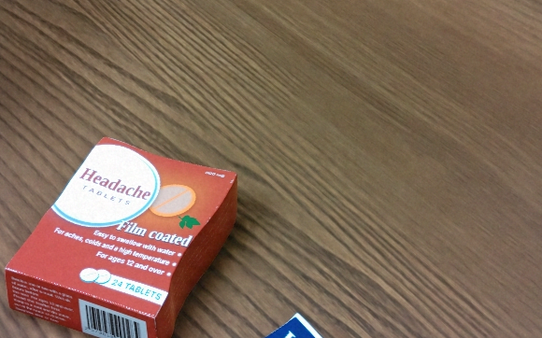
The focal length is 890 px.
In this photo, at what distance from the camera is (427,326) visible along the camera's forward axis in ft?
1.263

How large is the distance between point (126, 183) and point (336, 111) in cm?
13.8

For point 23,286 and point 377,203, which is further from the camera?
point 377,203

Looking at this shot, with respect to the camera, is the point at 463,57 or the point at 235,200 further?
the point at 463,57

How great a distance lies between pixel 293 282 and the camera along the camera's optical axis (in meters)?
0.400

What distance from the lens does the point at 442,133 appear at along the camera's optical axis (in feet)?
1.568

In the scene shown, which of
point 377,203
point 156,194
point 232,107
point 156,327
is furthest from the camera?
point 232,107

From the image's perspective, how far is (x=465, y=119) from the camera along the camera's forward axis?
1.599 ft

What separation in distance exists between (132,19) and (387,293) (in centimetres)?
24.9

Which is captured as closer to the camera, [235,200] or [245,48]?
[235,200]

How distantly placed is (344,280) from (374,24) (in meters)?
0.206

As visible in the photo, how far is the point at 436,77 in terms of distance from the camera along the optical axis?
0.513m

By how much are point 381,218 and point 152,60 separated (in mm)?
172

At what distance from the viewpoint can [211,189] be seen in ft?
1.303

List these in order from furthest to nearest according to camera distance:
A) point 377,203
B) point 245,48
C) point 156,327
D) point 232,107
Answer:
point 245,48, point 232,107, point 377,203, point 156,327

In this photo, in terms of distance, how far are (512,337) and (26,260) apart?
0.207 m

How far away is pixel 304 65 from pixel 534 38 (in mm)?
146

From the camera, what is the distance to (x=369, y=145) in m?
0.469

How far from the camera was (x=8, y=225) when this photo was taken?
41.8 cm

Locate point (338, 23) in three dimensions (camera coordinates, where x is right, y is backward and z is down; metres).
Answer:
(0.042, -0.549, -0.089)

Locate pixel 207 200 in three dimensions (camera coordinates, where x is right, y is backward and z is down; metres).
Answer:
(-0.028, -0.392, 0.014)

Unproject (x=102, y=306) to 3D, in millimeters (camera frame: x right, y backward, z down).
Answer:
(-67, -355, 55)

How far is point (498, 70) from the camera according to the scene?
0.521 metres
